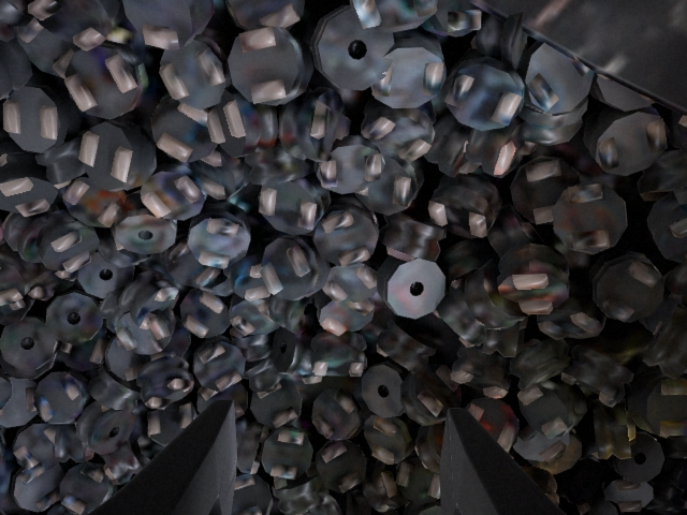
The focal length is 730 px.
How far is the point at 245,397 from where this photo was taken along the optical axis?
0.956 feet

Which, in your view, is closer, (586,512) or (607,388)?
(607,388)

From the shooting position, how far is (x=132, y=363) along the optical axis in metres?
0.29

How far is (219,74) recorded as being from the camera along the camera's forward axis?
0.632ft

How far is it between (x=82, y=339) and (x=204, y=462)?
203 mm

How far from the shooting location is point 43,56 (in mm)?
206

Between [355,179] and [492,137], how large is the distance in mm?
42

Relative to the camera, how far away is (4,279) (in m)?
0.25

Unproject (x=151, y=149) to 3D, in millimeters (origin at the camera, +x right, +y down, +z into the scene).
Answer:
(-57, -32, 217)

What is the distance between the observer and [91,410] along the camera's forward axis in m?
0.28

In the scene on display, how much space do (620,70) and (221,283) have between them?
5.92 inches

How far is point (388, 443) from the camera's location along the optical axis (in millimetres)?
274

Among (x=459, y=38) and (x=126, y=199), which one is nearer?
(x=459, y=38)

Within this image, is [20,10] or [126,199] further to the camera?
[126,199]

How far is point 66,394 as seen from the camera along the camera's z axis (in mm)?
282

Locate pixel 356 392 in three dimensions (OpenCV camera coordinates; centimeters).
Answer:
(0.5, 5.2, 28.2)

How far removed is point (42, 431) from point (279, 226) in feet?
0.46

